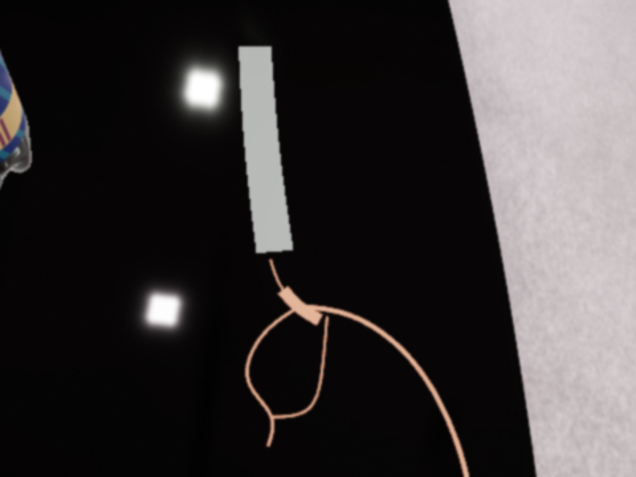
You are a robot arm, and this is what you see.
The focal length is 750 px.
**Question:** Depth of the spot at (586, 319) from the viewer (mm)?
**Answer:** 906 millimetres

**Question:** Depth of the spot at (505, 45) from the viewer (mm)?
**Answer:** 1083 millimetres

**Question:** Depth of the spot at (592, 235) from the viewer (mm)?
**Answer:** 961 millimetres

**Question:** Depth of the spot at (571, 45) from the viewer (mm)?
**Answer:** 1100 millimetres

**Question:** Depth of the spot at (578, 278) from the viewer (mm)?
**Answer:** 930 millimetres

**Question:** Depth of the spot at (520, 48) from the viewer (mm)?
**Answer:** 1085 millimetres

